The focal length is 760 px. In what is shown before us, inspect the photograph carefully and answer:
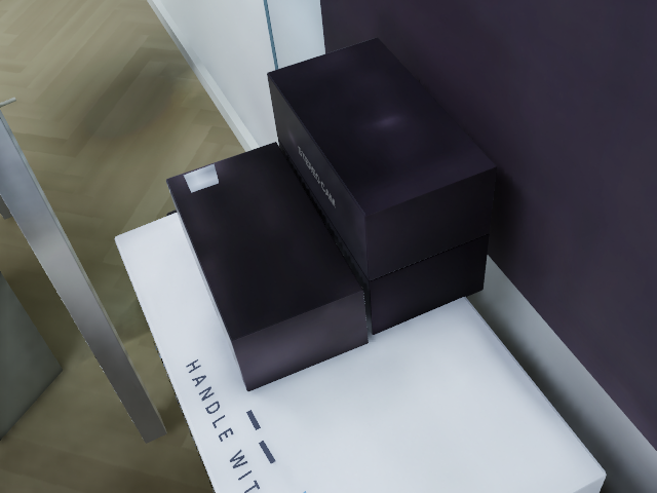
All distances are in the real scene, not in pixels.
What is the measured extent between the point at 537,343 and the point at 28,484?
85.3 cm

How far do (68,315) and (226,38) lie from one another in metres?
0.611

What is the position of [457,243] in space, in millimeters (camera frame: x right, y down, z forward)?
(103, -2, 606)

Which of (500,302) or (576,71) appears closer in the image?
(576,71)

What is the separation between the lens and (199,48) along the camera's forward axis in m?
1.787

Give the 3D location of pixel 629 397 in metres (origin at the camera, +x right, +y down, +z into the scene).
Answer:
(0.231, 0.116, 0.579)

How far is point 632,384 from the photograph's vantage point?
56.7 cm

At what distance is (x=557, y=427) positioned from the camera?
0.573 meters

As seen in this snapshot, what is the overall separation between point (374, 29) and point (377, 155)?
0.730ft

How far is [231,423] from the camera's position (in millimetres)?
601

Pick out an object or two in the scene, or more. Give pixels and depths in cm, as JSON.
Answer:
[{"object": "black box", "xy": [347, 104], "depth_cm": 62.5}]

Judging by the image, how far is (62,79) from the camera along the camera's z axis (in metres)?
1.923

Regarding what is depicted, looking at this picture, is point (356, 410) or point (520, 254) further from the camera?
point (520, 254)

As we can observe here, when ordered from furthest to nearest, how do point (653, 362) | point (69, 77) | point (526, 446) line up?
1. point (69, 77)
2. point (526, 446)
3. point (653, 362)

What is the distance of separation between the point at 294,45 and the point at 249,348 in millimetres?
629

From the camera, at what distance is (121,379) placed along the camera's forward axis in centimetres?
107.8

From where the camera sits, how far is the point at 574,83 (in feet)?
1.602

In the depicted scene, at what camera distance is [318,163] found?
0.607m
